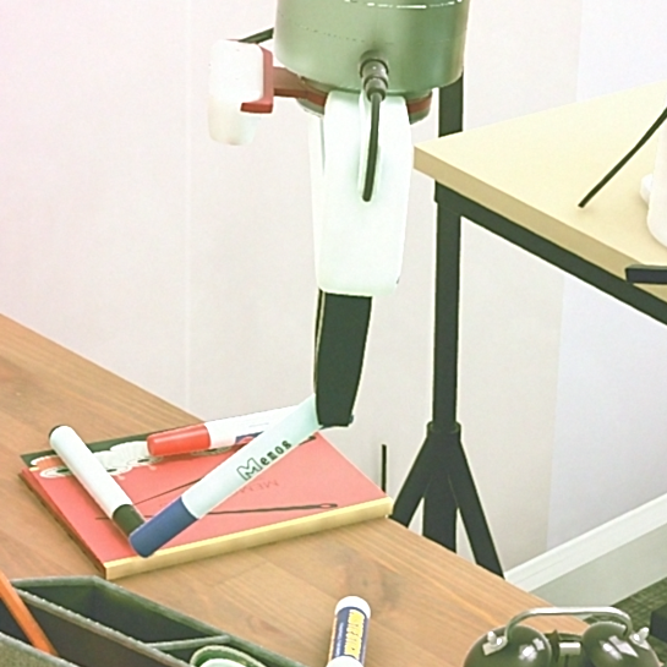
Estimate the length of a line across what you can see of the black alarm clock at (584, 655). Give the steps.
Physical size ≈ 9.0 cm
Edge pixels: (465, 655), (655, 655)
Size in pixels = 655 - 465 = 190 px
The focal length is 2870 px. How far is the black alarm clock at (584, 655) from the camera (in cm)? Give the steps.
Distance from the camera = focal length × physical size / size in pixels = 2870 × 9.0 / 190 = 135.9 cm
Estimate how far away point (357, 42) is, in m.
1.272
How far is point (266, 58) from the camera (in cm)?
134.6
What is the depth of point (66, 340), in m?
2.358
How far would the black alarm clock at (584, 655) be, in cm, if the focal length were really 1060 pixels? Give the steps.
Distance from the camera = focal length × physical size / size in pixels = 1060 × 9.0 / 190 = 50.2 cm
